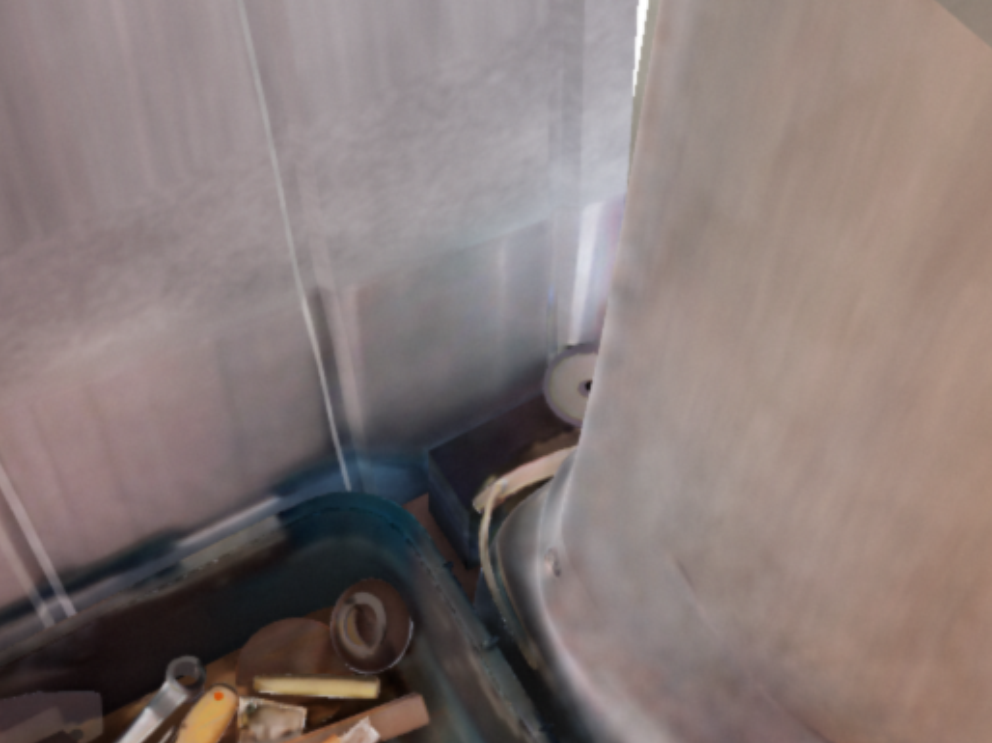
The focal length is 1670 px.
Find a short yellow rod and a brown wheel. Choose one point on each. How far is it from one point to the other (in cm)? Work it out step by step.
Short yellow rod: pixel (302, 686), depth ≈ 123.8 cm
Brown wheel: pixel (358, 618), depth ≈ 125.1 cm
Offset in the image plane ≈ 6.3 cm
Depth offset = 125.1 − 123.8 = 1.3 cm
Straight-line distance = √(offset in the image plane² + depth offset²) = √(6.3² + 1.3²) = 6.4 cm
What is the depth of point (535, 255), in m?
1.156
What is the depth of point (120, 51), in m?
0.804
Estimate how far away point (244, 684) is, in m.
1.257
